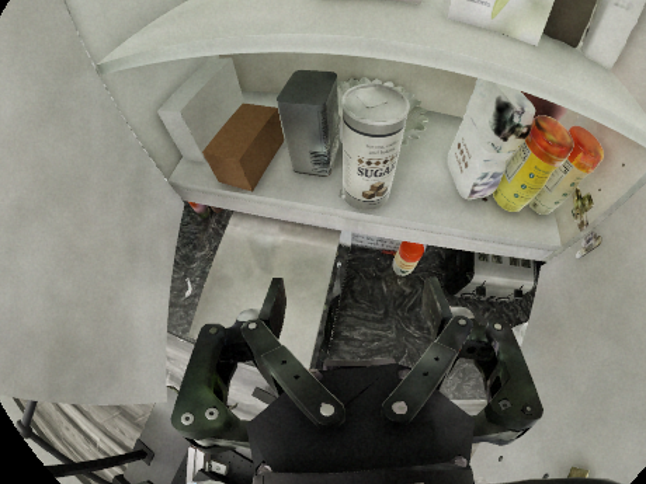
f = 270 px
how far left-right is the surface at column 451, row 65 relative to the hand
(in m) right 0.084 m
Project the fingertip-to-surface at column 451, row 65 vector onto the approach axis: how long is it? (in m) 0.084 m
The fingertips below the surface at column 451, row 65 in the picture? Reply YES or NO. YES
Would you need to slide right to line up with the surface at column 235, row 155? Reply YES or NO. NO
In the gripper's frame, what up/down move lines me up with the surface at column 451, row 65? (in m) up 0.147 m
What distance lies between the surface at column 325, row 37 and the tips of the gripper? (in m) 0.194 m
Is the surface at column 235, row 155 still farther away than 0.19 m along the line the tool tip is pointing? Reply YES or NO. YES
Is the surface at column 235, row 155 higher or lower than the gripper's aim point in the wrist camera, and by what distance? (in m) up 0.039 m
